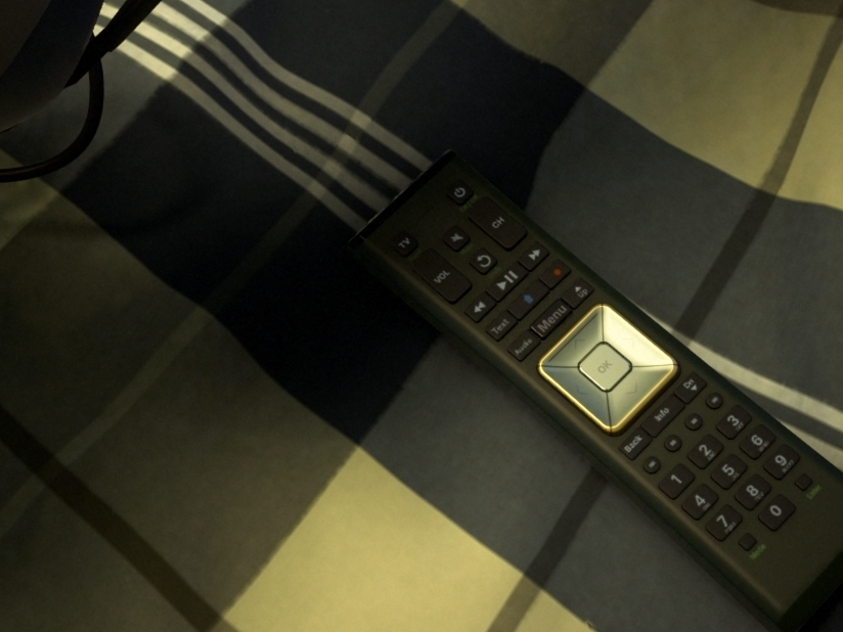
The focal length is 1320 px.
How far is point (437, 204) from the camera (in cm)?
45.5
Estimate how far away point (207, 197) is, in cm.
49.4
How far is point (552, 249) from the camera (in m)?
0.44
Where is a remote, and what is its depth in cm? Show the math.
Location: (696, 422)
Opposite edges: (567, 442), (667, 331)
Apparent size = sqrt((667 - 567)**2 + (442 - 331)**2) = 149 px
Physical size ~ 4.8 cm
Depth = focal length * physical size / apparent size = 1320 * 4.8 / 149 = 42.5 cm
